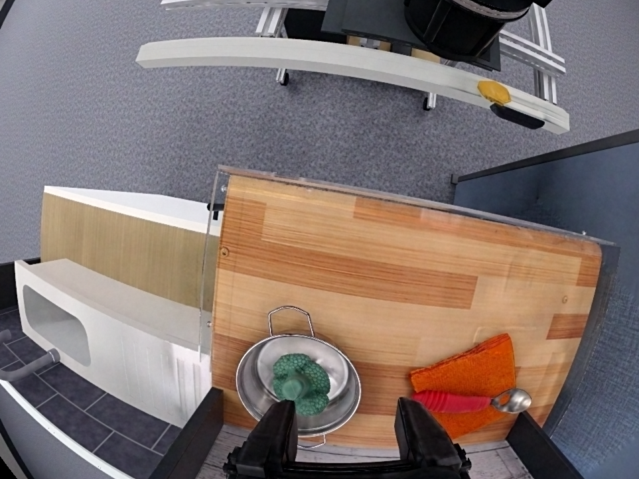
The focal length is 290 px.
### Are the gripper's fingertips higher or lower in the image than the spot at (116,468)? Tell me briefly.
The gripper's fingertips are higher in the image.

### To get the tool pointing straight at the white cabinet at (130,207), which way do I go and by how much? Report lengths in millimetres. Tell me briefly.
Move 308 mm left and 114 mm up.

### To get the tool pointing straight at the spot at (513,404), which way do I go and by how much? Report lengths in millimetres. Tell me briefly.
Move 179 mm right and 95 mm down.

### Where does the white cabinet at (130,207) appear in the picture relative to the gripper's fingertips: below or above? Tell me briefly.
The white cabinet at (130,207) appears above the gripper's fingertips in the picture.

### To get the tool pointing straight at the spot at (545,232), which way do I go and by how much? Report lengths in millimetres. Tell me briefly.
Move 194 mm right and 87 mm up.

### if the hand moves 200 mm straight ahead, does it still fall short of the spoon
no

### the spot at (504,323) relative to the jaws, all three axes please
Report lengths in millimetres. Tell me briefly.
Travel 152 mm right, 1 mm up and 104 mm forward.

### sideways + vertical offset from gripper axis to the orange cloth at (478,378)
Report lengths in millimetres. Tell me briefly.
Move 126 mm right and 50 mm down.

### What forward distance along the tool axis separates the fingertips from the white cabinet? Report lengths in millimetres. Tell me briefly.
217 mm ahead.

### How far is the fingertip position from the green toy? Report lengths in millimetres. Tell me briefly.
The fingertips are 84 mm from the green toy.

